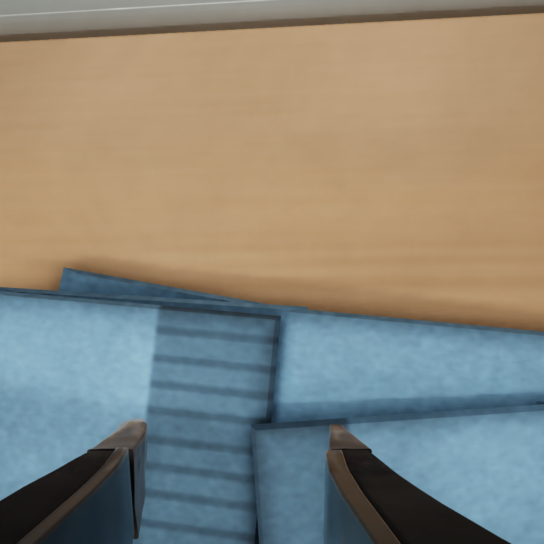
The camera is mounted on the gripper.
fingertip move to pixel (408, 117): Right: 4.7 centimetres, then up: 5.5 centimetres, then forward: 8.9 centimetres.
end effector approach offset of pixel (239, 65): 10.3 centimetres.
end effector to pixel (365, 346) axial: 5.4 centimetres.
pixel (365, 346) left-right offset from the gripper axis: Right: 3.1 centimetres.
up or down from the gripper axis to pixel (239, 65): Up.
